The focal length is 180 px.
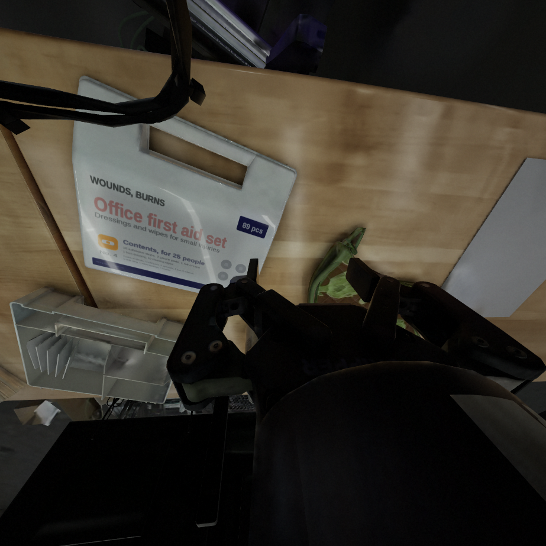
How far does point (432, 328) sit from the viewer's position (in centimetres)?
11.3

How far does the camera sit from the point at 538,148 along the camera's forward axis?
245 mm

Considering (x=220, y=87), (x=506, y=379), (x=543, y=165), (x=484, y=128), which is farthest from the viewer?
(x=543, y=165)

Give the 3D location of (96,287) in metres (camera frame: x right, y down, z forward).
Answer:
(-0.277, 0.022, 0.265)

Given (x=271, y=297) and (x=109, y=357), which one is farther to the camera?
(x=109, y=357)

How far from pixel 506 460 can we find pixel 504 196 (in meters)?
0.412

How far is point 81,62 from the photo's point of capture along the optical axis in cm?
15.6

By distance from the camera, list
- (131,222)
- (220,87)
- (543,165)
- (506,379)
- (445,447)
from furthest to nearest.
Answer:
(543,165), (131,222), (220,87), (506,379), (445,447)

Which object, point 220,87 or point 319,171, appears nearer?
point 220,87

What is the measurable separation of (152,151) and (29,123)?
0.118m

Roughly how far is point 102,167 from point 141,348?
0.855 ft

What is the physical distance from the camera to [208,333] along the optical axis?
0.247 feet

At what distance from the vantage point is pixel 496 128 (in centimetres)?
22.6

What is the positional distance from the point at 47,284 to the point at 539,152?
71.7 centimetres

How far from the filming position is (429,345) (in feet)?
0.252

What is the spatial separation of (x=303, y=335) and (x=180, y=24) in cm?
9.1

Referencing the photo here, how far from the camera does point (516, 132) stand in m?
0.232

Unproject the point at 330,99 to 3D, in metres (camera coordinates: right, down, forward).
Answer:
(0.060, -0.188, 0.192)

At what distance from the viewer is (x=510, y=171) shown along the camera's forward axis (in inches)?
10.03

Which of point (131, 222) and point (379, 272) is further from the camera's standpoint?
point (379, 272)

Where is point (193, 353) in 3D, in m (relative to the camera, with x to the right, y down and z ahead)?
(-0.031, 0.031, 0.067)

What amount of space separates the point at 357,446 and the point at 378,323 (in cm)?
5.6

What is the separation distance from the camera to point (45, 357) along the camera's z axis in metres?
0.286
